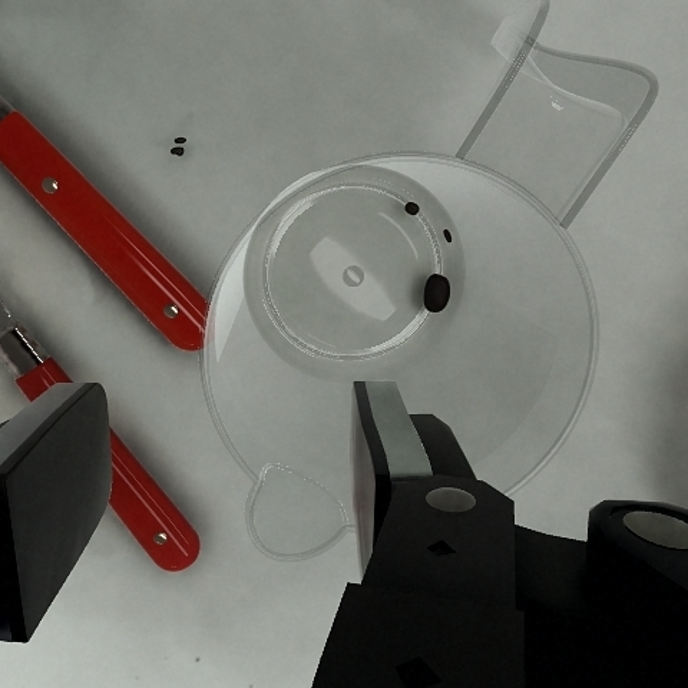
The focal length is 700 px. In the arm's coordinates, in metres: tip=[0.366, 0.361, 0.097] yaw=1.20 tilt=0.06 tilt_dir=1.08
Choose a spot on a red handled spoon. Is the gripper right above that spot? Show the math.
Red handled spoon: pixel (164, 281)
Spot straight below the gripper: (246, 286)
Error right in the picture ≈ -0.024 m
Error up in the picture ≈ 0.002 m
Picture right, in the arm's axes = (cos(yaw), sin(yaw)) = (cos(1.20), sin(1.20)) = (0.362, 0.932)
Picture up, in the arm's axes = (-sin(yaw), cos(yaw)) = (-0.932, 0.362)
Move = error right × picture right + error up × picture up = -0.024 × (0.362, 0.932) + 0.002 × (-0.932, 0.362) = (-0.011, -0.022) m
New position = tip + move = (0.366, 0.361) + (-0.011, -0.022) = (0.355, 0.339) m
Distance to move = √((-0.011)² + (-0.022)²) = 0.025 m
Lined up (within 0.02 m)? 0.025 ≥ 0.02, so no
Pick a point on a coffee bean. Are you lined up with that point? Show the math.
Coffee bean: pixel (435, 301)
Spot straight below the gripper: (246, 286)
Error right in the picture ≈ 0.059 m
Error up in the picture ≈ -0.006 m
Picture right, in the arm's axes = (cos(yaw), sin(yaw)) = (cos(1.20), sin(1.20)) = (0.362, 0.932)
Picture up, in the arm's axes = (-sin(yaw), cos(yaw)) = (-0.932, 0.362)
Move = error right × picture right + error up × picture up = 0.059 × (0.362, 0.932) + (-0.006) × (-0.932, 0.362) = (0.027, 0.053) m
New position = tip + move = (0.366, 0.361) + (0.027, 0.053) = (0.393, 0.414) m
Distance to move = √(0.027² + 0.053²) = 0.059 m
Lined up (within 0.02 m)? 0.059 ≥ 0.02, so no
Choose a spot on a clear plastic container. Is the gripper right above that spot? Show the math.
Clear plastic container: pixel (513, 212)
Spot straight below the gripper: (246, 286)
Error right in the picture ≈ 0.061 m
Error up in the picture ≈ 0.029 m
Picture right, in the arm's axes = (cos(yaw), sin(yaw)) = (cos(1.20), sin(1.20)) = (0.362, 0.932)
Picture up, in the arm's axes = (-sin(yaw), cos(yaw)) = (-0.932, 0.362)
Move = error right × picture right + error up × picture up = 0.061 × (0.362, 0.932) + 0.029 × (-0.932, 0.362) = (-0.005, 0.067) m
New position = tip + move = (0.366, 0.361) + (-0.005, 0.067) = (0.361, 0.428) m
Distance to move = √((-0.005)² + 0.067²) = 0.067 m
Lined up (within 0.02 m)? 0.067 ≥ 0.02, so no
